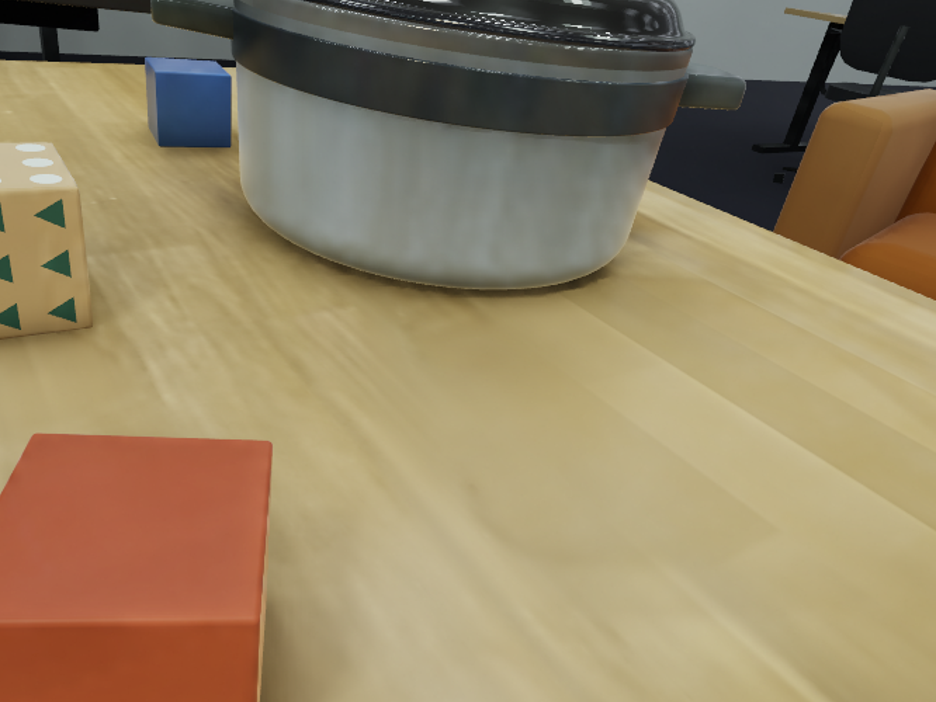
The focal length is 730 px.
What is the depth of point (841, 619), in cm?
10.6
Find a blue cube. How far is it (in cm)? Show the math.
Location: (200, 106)
Edge pixels: (188, 60), (188, 147)
Size in pixels = 147 - 60 = 87 px
Real size ≈ 3.2 cm
Depth = focal length × real size / size in pixels = 730 × 3.2 / 87 = 26.9 cm
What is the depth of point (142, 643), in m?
0.061
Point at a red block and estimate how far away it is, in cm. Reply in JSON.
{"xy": [72, 570], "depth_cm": 6.3}
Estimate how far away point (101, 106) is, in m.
0.294
